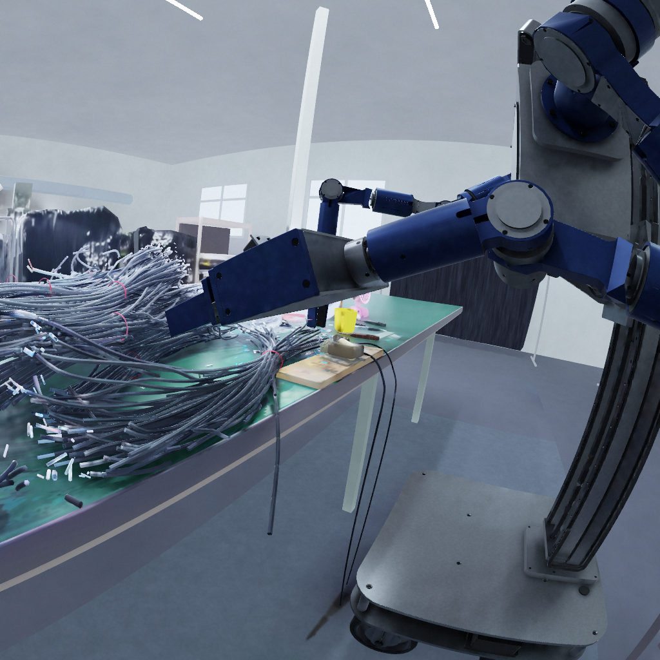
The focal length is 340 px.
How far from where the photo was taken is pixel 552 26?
0.151 meters

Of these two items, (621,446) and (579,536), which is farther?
(579,536)

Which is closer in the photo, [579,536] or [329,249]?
[329,249]

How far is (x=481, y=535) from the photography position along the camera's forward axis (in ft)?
2.120

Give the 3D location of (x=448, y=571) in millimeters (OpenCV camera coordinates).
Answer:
(243, 493, 546)

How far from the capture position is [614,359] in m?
0.510

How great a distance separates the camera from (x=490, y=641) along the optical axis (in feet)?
1.269

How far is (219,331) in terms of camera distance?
601mm

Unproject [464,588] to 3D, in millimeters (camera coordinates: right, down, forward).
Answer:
(263, 506, 498)

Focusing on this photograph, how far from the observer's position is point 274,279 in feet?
0.696

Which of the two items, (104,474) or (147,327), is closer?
(104,474)

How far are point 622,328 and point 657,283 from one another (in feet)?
1.634

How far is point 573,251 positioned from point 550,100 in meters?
0.300

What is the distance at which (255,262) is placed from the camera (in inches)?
8.55

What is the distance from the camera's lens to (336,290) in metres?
0.228

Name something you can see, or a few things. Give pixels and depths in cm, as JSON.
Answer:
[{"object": "loose dark grey cable", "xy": [274, 495], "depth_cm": 25.6}, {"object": "yellow tub", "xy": [343, 316], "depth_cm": 84.5}]

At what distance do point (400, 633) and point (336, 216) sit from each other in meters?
0.881

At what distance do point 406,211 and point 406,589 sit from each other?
31.66 inches
